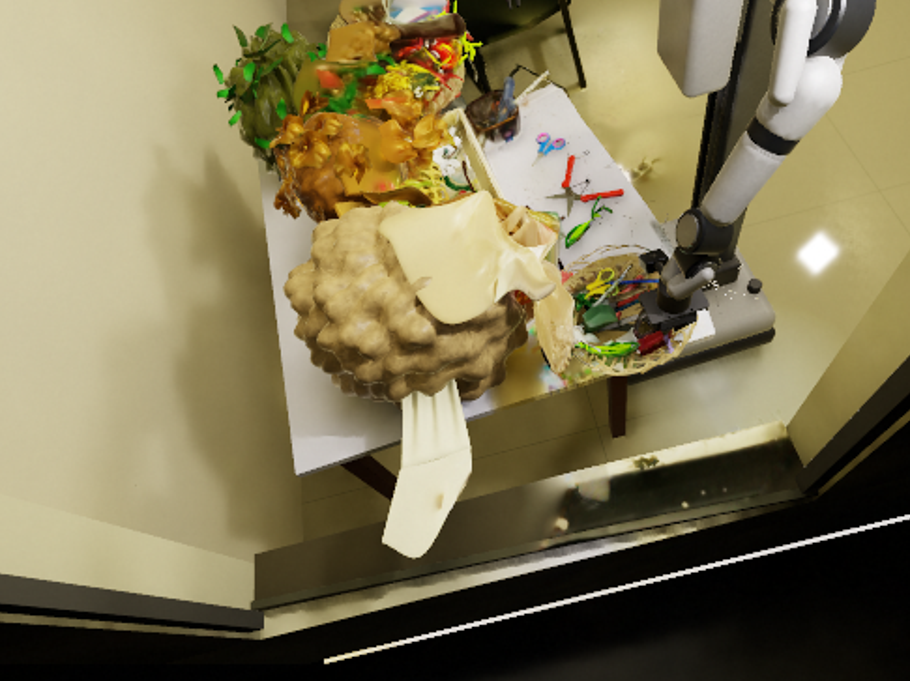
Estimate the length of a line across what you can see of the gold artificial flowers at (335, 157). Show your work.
True size: about 33.2 cm
Edge pixels: (275, 157), (432, 157)
Size in the image = 432 - 275 = 157 px
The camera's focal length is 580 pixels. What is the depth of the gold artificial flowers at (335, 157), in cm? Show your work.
Distance from the camera = focal length * true size / size in the image = 580 * 33.2 / 157 = 122.6 cm
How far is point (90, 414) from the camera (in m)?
1.109
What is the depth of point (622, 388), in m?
1.487
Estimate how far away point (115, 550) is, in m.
0.829
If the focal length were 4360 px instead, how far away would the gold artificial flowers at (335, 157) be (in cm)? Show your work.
Distance from the camera = focal length * true size / size in the image = 4360 * 33.2 / 157 = 922.0 cm
